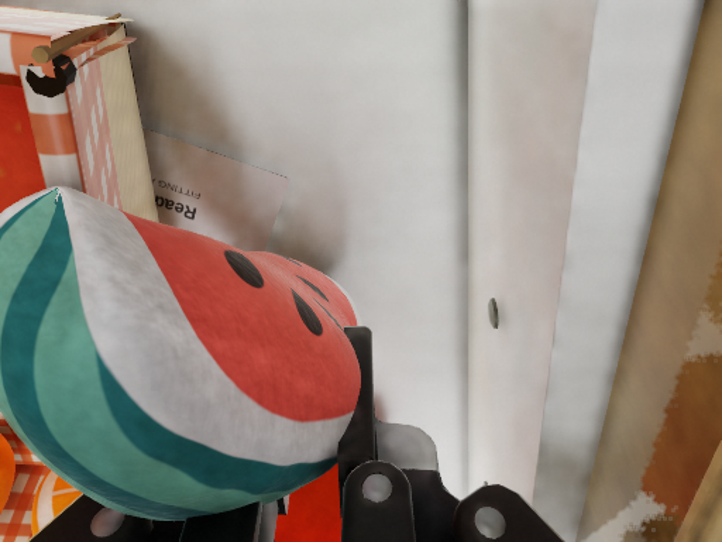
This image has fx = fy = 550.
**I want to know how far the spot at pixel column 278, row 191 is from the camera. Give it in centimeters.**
18.2 cm.

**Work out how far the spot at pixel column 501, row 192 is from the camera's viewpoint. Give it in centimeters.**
13.0 cm.

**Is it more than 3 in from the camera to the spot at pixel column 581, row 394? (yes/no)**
Yes.

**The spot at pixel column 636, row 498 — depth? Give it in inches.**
3.9 in.

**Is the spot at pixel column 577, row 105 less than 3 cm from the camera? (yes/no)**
No.

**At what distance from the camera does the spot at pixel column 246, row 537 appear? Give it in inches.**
3.4 in.

